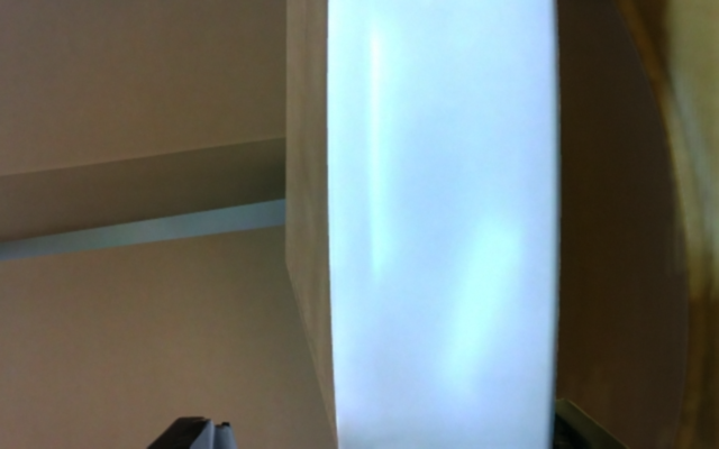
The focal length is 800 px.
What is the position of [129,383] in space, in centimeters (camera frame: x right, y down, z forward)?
(-15.8, 10.9, 55.1)

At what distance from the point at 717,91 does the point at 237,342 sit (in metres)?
0.518

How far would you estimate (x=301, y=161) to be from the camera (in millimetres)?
502

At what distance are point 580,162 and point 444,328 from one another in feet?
0.199

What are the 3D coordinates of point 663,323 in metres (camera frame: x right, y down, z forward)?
(0.042, 0.014, 0.111)

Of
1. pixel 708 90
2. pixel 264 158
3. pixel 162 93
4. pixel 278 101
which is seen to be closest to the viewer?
pixel 708 90

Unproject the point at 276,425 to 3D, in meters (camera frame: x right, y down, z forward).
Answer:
(-0.055, 0.135, 0.538)

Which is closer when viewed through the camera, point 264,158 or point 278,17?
point 278,17

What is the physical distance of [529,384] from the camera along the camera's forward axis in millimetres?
74

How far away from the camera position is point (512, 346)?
74 mm

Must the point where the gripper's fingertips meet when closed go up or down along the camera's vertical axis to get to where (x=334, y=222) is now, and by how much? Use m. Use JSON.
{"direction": "up", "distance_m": 0.027}

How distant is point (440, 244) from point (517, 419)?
0.018m

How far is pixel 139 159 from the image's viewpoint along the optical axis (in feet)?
2.033

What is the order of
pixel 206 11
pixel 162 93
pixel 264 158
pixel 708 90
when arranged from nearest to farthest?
pixel 708 90, pixel 206 11, pixel 162 93, pixel 264 158

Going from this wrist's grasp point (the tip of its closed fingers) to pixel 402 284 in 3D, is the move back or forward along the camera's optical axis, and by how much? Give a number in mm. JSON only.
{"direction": "back", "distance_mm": 19}

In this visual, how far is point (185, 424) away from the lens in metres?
0.087

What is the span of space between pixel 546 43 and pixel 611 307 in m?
0.064

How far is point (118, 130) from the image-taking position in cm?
58.9

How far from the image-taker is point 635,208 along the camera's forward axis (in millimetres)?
114

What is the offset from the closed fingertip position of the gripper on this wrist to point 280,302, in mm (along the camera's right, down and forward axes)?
(-64, 33, 521)

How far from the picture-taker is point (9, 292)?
59.4cm

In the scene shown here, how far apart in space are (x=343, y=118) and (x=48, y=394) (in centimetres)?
51.7

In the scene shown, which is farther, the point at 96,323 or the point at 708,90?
the point at 96,323

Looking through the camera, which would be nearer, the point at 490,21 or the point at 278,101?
the point at 490,21

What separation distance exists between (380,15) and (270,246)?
0.589 meters

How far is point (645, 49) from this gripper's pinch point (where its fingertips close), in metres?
0.061

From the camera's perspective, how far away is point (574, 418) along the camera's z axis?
0.086 metres
